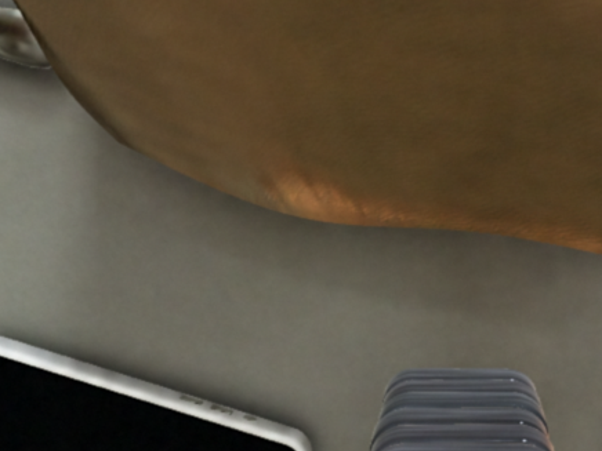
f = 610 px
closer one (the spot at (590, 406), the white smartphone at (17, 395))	The spot at (590, 406)
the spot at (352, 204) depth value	23.0 centimeters
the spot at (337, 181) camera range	22.1 centimeters
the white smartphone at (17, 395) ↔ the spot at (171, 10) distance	22.5 centimeters
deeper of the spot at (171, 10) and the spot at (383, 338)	The spot at (383, 338)
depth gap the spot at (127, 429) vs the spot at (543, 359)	4.3 centimeters
